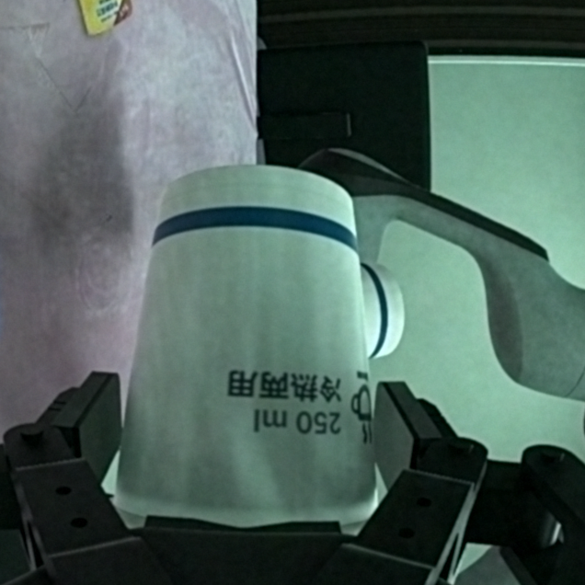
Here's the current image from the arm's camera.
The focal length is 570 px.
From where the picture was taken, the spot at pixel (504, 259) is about 49.4 cm away.
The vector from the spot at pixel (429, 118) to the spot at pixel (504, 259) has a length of 92.2 cm.
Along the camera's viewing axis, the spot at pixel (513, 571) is 10.3 cm out.
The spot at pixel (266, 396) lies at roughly 11.7 cm from the camera.
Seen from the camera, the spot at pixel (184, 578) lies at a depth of 7.1 cm.
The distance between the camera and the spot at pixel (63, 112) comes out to 48.8 cm.
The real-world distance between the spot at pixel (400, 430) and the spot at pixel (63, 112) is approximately 47.7 cm.
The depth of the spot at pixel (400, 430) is 12.7 cm.
